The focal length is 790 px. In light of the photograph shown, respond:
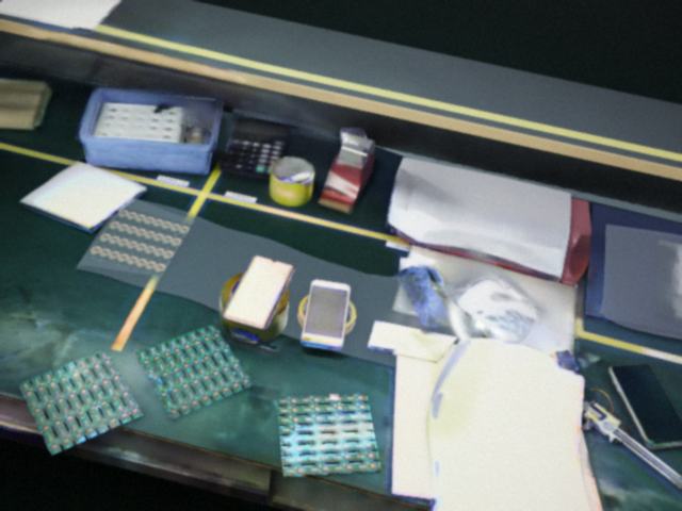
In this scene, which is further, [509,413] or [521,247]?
[521,247]

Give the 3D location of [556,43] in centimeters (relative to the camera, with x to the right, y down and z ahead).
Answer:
(57.3, -56.5, 209.2)

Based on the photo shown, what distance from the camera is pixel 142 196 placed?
4.826 feet

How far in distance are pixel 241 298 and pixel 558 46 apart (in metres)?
1.283

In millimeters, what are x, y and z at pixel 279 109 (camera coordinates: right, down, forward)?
(-134, -322, 1728)

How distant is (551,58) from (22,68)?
4.203ft

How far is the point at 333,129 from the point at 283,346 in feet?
2.013

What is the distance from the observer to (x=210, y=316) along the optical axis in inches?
50.34

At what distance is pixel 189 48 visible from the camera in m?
1.581

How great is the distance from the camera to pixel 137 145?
1.474 m

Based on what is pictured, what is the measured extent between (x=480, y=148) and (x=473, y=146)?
1.5cm

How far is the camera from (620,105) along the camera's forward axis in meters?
1.605

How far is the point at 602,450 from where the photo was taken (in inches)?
46.25

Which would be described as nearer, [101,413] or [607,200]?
[101,413]

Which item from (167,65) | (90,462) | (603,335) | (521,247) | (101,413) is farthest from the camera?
(90,462)

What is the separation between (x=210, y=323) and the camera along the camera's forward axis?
1269 mm

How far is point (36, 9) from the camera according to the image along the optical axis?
63.40 inches
